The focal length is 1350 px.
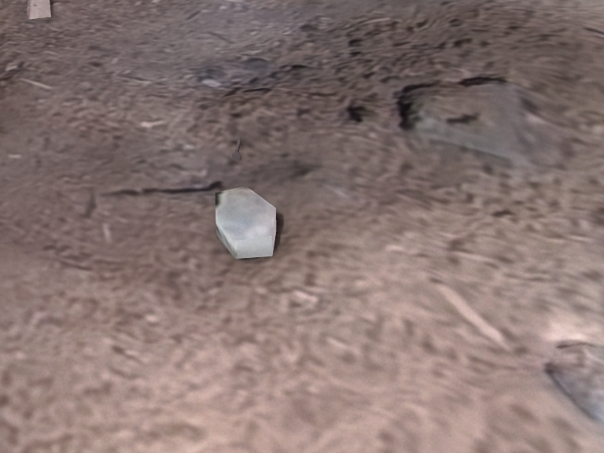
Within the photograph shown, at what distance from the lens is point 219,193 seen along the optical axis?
75.0 centimetres

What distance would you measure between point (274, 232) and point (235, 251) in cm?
2.7

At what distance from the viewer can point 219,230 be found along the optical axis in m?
0.733

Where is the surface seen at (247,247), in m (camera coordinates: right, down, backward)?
(-0.029, 0.011, -0.723)

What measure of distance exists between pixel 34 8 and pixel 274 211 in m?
0.299

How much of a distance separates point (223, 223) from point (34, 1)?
29.9 centimetres

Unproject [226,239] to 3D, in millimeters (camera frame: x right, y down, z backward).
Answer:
(-41, 7, -730)

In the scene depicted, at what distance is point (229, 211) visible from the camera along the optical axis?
737mm

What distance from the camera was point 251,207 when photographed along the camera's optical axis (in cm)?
73.9

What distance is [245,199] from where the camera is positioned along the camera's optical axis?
0.744 m

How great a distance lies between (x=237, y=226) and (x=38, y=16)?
290 mm

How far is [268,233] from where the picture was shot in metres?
0.721

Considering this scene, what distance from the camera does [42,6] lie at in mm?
936

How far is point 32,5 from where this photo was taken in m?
0.937

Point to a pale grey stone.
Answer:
(255, 227)
